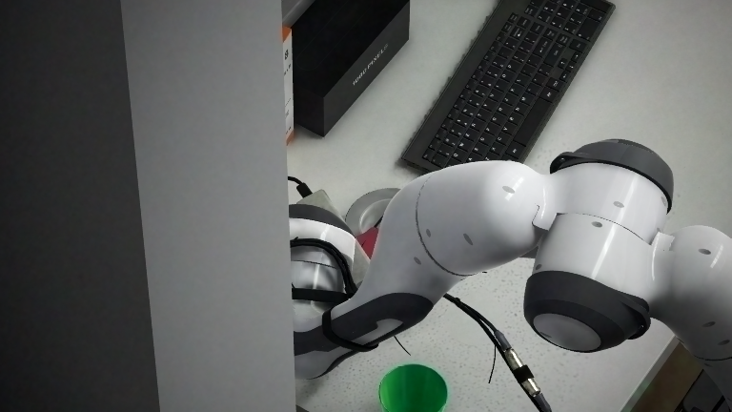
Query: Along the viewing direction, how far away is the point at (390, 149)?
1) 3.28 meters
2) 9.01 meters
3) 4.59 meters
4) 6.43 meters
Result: 1
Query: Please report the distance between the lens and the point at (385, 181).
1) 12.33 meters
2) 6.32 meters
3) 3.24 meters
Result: 3
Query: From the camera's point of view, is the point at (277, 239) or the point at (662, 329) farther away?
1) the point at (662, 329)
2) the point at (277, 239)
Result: 1
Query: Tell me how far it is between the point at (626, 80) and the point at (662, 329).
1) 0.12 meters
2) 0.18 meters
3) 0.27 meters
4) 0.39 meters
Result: 4
